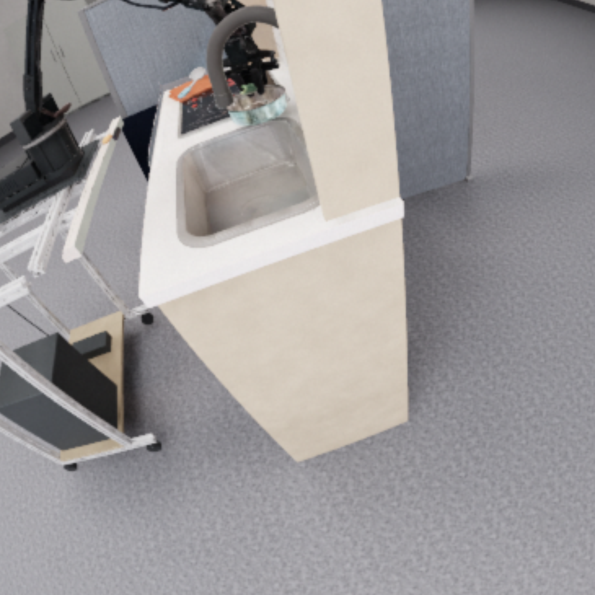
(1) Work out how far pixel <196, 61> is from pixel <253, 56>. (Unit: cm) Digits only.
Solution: 46.3
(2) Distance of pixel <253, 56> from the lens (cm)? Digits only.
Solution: 48.8
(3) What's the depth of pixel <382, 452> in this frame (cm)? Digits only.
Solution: 83.4
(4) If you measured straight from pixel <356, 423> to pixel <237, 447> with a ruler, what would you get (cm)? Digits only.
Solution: 32.5
